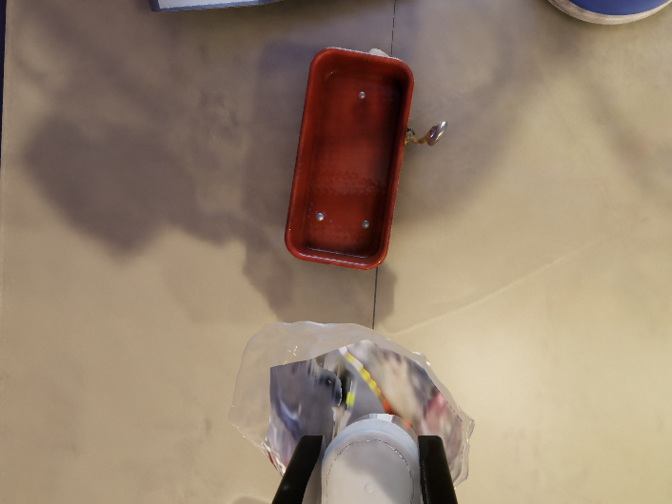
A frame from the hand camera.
the red toy wagon near (x=358, y=178) distance from viewpoint ... 21 cm
measured depth of the surface at (x=70, y=261) ... 26 cm
extra depth of the surface at (x=95, y=56) over the surface at (x=333, y=75) ... 4 cm
closer one (the surface at (x=179, y=48), the surface at (x=292, y=203)) ... The surface at (x=292, y=203)
the surface at (x=345, y=184) z-depth ... 21 cm
